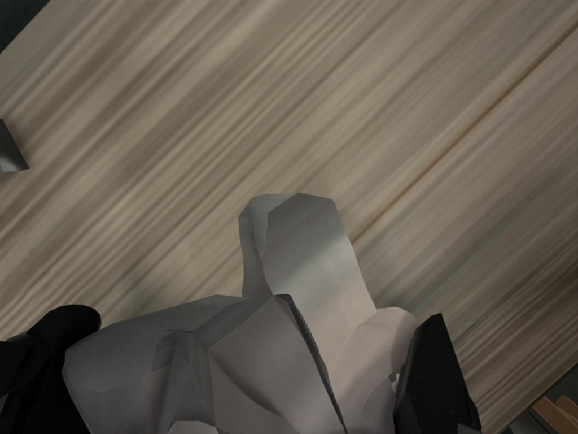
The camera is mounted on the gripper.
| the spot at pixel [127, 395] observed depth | 72 mm. |
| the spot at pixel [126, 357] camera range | 73 mm. |
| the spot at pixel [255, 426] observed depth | 75 mm. |
